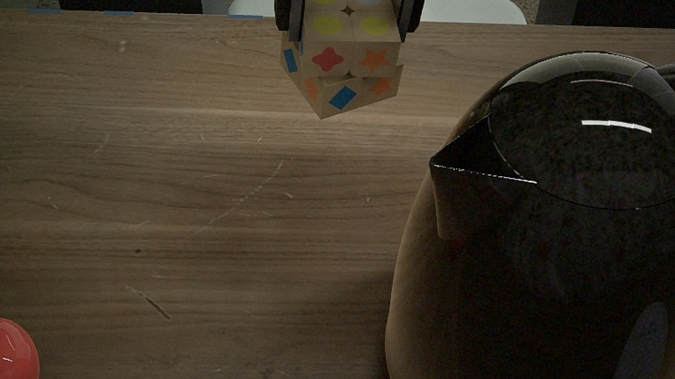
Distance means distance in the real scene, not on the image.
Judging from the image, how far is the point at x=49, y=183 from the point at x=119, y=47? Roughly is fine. 14 centimeters.
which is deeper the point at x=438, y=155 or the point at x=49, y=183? The point at x=49, y=183.
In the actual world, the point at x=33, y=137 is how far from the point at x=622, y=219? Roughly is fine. 44 centimeters.
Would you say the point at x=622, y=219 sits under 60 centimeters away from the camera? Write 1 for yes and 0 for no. 1
